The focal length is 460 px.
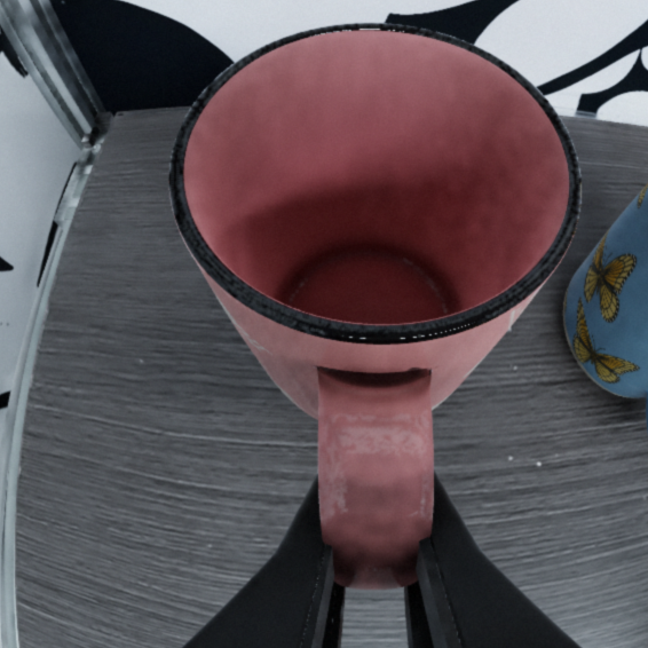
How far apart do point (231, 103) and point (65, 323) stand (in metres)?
0.206

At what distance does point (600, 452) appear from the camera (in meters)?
0.197

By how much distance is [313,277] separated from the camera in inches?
7.63

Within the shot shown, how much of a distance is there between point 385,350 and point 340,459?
1.9 centimetres

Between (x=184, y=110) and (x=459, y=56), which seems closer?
(x=459, y=56)

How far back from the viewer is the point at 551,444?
0.663ft

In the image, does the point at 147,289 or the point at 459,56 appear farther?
the point at 147,289

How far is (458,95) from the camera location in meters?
0.109

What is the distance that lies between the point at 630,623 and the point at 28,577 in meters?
0.322

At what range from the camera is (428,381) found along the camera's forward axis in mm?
80

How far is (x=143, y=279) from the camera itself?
0.823 feet

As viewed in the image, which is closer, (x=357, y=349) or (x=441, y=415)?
(x=357, y=349)

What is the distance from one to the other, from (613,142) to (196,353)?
0.307m

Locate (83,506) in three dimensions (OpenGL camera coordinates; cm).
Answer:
(-13.1, -10.3, -21.2)

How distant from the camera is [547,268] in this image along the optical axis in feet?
0.233

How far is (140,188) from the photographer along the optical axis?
10.76 inches

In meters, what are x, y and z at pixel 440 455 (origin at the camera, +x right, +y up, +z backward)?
(0.054, -0.064, -0.208)
